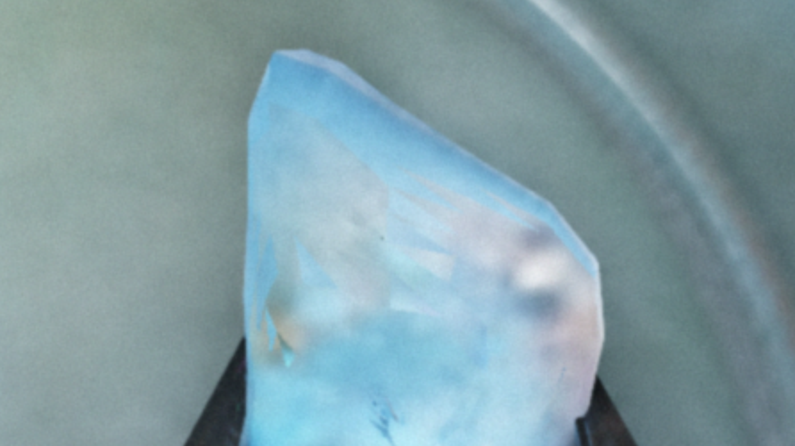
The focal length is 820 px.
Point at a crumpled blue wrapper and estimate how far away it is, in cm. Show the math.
Pixel: (409, 314)
Opposite edges: (244, 299), (602, 303)
Size in pixels = √((602 − 244)² + (303 − 299)²) = 358 px
Real size ≈ 4.3 cm
Distance from the camera = focal length × real size ÷ size in pixels = 820 × 4.3 ÷ 358 = 9.8 cm
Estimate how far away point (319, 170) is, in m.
0.095
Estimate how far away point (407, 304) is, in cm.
9.4
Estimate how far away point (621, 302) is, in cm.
15.5
